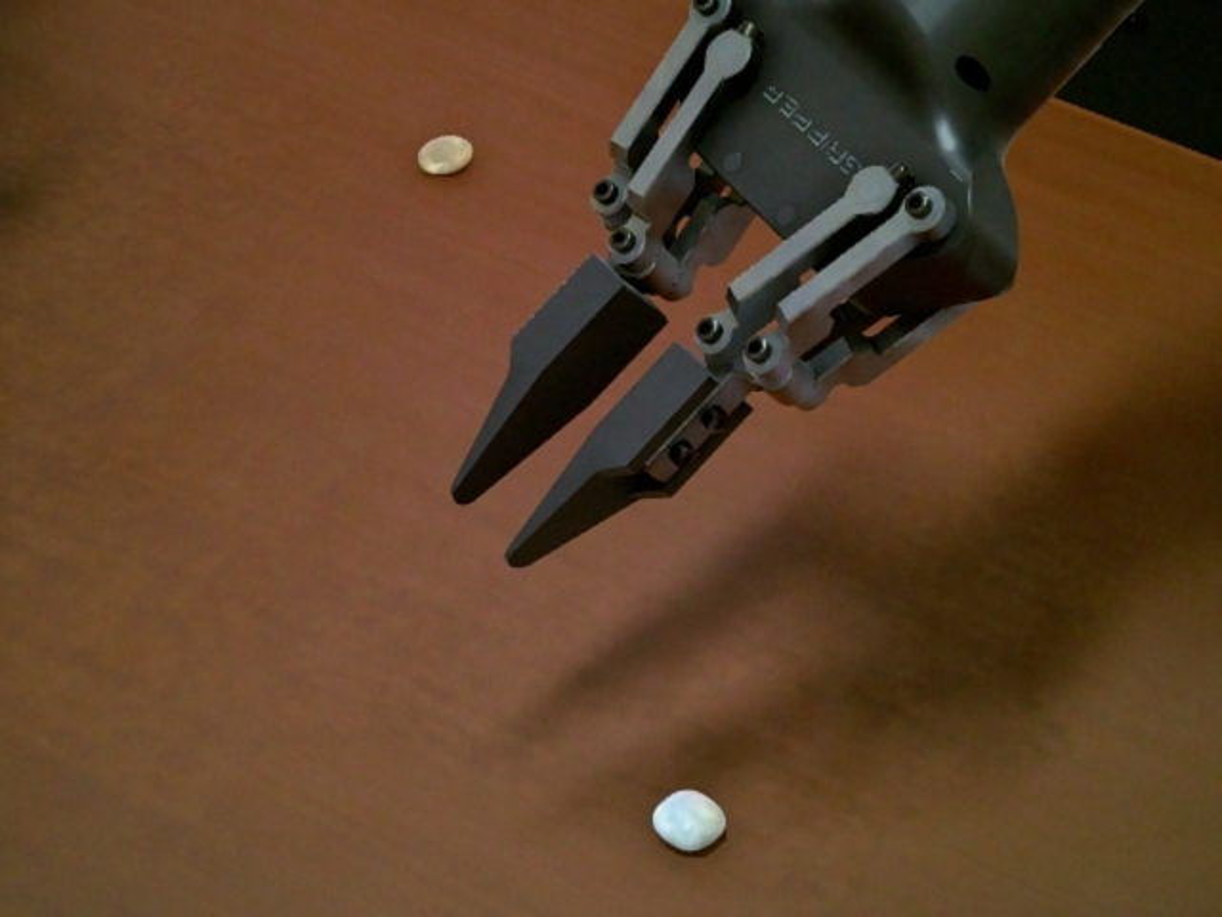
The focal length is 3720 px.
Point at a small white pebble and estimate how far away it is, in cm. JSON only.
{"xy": [701, 816], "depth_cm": 83.0}
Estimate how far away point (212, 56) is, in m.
1.04
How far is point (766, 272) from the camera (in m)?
0.76
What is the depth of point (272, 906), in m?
0.82
